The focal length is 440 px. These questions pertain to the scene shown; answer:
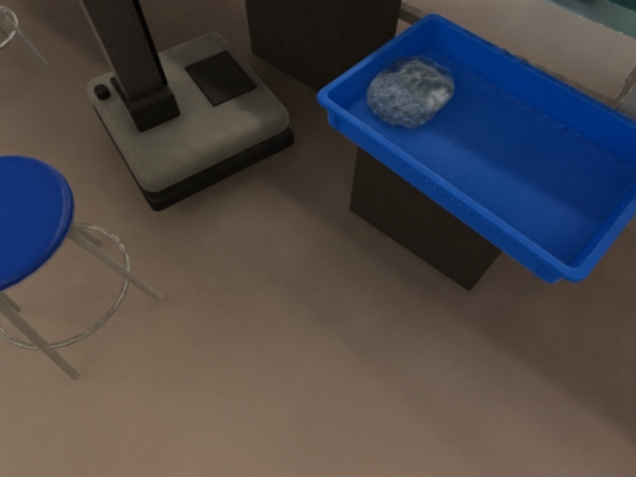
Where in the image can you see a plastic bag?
[406, 92]

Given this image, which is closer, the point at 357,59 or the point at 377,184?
the point at 377,184

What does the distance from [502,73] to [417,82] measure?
0.201 m

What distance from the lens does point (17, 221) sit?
791 mm

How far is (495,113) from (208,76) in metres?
0.839

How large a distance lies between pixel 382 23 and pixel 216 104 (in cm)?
65.3

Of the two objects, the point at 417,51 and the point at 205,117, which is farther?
the point at 205,117

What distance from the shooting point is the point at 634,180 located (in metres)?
0.861

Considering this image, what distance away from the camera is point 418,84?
91.3 cm

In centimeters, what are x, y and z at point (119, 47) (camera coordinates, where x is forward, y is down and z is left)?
(103.4, -45.6, 47.2)

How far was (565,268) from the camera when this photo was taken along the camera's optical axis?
0.685m

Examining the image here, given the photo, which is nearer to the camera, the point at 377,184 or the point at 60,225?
the point at 60,225

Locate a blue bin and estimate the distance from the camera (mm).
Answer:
(528,149), 899 mm

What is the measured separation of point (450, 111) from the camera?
0.950 meters

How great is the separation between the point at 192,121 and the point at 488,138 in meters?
0.795

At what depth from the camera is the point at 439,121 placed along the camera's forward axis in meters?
0.936

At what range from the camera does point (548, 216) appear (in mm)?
820

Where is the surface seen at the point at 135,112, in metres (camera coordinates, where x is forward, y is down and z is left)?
(1.159, -0.336, 0.487)

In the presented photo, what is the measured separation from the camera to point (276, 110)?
1272mm
